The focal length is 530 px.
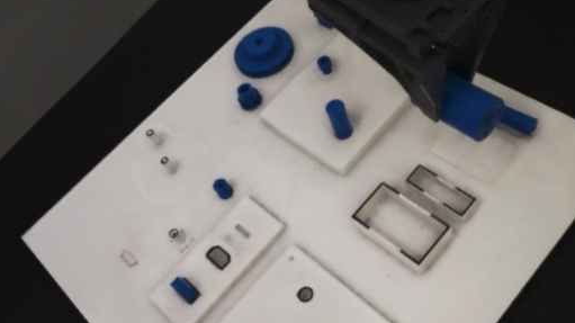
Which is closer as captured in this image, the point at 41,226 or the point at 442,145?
the point at 442,145

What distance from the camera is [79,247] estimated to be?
0.502 m

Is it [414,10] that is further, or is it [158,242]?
[158,242]

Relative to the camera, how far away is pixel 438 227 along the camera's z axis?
1.324ft

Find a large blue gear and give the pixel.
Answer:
(262, 57)

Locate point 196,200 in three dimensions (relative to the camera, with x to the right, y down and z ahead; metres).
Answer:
(-0.082, 0.036, 0.491)

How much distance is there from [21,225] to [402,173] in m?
0.376

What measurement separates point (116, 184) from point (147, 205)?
4.8 cm

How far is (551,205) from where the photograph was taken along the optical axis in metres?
0.393

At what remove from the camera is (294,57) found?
1.797 feet

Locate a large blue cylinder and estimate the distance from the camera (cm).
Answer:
(474, 123), 35.3 cm

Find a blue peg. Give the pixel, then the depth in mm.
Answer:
[341, 118], 440 mm

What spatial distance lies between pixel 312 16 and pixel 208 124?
6.33 inches

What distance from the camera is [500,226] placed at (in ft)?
1.300

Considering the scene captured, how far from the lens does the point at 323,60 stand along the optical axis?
50.0 centimetres

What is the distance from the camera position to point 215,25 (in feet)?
2.027

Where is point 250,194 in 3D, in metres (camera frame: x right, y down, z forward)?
(-0.033, 0.029, 0.478)

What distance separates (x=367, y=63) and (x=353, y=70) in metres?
0.014

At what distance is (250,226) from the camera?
45.0 cm

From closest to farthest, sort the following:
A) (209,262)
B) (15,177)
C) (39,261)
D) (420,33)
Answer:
(420,33) → (209,262) → (39,261) → (15,177)
